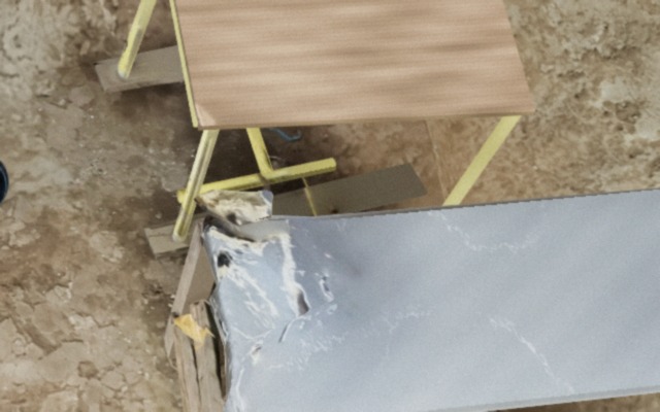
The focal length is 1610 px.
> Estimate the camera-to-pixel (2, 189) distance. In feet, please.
Approximately 9.7 ft.
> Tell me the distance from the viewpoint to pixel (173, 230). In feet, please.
Approximately 10.1 ft.
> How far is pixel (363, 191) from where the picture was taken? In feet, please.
It's about 10.6 ft away.
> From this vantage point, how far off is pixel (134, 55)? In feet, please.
The camera is 10.2 ft from pixel (134, 55).
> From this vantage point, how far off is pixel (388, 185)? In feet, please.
Roughly 10.6 ft from the viewpoint.
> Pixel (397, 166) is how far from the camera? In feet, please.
Roughly 10.7 ft.
